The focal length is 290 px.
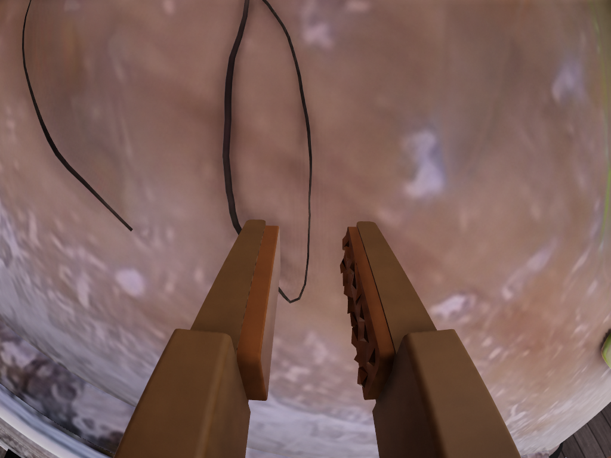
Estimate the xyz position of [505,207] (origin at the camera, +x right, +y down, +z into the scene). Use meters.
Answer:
(0.071, -0.007, 0.087)

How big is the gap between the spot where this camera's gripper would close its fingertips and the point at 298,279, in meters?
0.034

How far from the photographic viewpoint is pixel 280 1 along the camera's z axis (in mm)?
61

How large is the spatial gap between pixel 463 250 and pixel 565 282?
0.251ft

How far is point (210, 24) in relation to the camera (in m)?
0.063

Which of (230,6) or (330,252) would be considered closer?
(230,6)

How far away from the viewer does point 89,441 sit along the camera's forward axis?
10.7 centimetres

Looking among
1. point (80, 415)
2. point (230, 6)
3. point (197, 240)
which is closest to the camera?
point (230, 6)

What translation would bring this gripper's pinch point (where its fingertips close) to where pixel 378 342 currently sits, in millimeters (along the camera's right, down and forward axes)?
(8, 10, -31)

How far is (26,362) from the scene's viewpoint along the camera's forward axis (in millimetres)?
112

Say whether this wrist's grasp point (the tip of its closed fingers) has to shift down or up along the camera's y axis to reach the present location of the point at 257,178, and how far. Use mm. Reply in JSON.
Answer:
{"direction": "up", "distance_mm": 19}

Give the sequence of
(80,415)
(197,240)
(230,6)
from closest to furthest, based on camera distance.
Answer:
(230,6)
(197,240)
(80,415)

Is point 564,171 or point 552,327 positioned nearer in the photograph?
point 564,171

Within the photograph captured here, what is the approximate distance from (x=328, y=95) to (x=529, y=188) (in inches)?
3.08

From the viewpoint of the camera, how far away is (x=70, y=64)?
0.206 ft

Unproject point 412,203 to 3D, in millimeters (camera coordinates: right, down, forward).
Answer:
(33, -8, 86)

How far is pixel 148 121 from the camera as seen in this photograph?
2.90 inches

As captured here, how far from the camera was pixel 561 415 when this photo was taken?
19.8 centimetres

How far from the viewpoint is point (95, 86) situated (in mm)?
67

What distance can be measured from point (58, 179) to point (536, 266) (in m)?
0.194

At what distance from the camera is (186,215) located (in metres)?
0.087

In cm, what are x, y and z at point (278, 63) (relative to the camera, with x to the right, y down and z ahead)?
(-0.7, -4.3, 6.9)

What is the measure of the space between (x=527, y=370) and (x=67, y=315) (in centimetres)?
26.9

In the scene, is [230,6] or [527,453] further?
[527,453]

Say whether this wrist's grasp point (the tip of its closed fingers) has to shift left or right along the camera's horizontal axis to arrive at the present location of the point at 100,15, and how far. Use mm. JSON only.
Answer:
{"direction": "left", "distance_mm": 64}

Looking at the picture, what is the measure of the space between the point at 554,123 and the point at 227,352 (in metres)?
0.118

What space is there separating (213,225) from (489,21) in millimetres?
108
